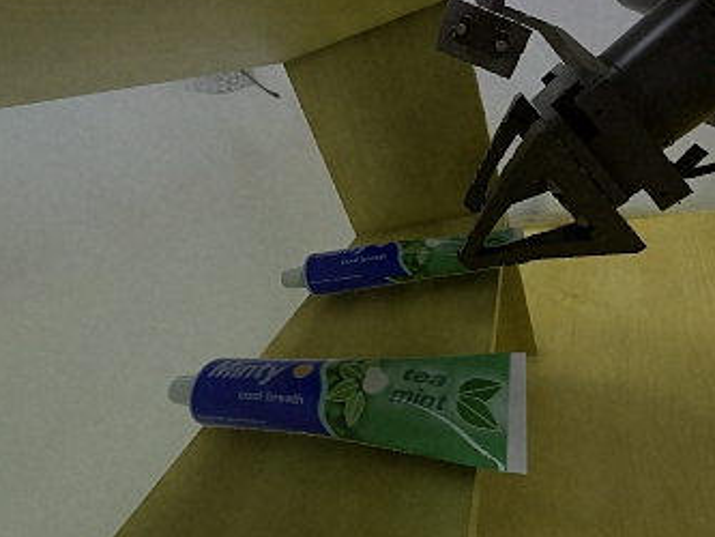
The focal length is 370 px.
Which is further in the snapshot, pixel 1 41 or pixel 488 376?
pixel 488 376

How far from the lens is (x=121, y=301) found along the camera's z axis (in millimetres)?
271

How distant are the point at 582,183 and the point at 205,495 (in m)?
0.20

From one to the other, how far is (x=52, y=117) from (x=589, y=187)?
29.8cm

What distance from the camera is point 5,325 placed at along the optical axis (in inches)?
9.17

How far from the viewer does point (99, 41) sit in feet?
0.38

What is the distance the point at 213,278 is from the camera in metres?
0.32

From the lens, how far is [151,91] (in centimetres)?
28.6

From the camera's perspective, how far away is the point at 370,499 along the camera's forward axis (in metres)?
0.15

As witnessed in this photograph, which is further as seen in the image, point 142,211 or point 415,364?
point 142,211

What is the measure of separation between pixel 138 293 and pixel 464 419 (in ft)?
0.76

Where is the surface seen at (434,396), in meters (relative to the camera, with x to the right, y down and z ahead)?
(0.033, 0.049, 0.147)

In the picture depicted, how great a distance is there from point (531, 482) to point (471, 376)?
0.657ft

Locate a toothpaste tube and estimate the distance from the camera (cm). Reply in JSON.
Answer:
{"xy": [363, 263], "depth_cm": 25.5}

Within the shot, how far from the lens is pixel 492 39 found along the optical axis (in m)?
0.14

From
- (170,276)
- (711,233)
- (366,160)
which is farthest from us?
(711,233)

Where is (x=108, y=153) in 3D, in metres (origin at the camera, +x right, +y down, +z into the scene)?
(-0.155, -0.077, 0.269)

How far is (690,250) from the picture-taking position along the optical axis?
39.1 cm
